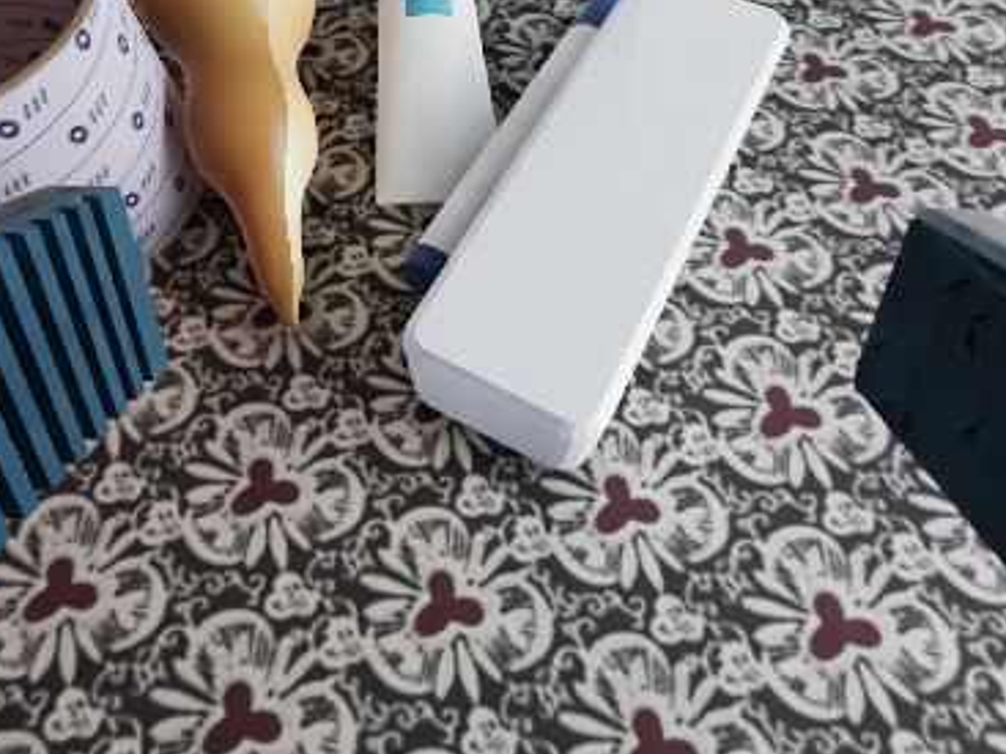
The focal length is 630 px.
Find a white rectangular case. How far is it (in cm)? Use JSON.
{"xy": [683, 72], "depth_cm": 16.6}
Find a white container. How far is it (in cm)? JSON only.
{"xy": [450, 111], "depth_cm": 18.4}
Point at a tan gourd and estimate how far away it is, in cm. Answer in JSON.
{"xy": [217, 6], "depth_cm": 16.3}
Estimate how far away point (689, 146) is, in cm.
15.5
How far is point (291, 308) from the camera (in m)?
0.159
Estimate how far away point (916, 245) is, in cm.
6.8
